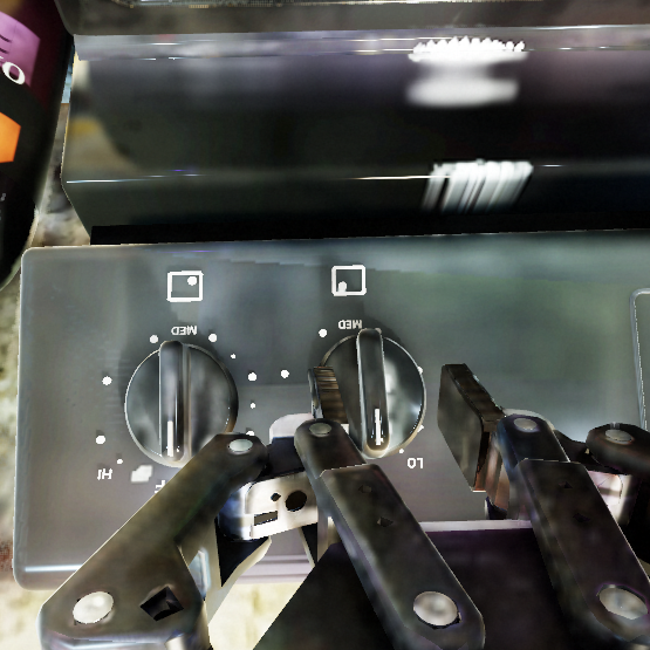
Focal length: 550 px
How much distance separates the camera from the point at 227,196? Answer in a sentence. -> I'd estimate 0.301m.
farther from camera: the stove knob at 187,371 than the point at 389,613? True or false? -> True.
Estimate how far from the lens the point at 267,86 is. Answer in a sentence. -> I'd say 0.315m.
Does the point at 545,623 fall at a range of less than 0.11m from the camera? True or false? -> True.
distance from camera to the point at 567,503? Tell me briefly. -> About 0.093m.
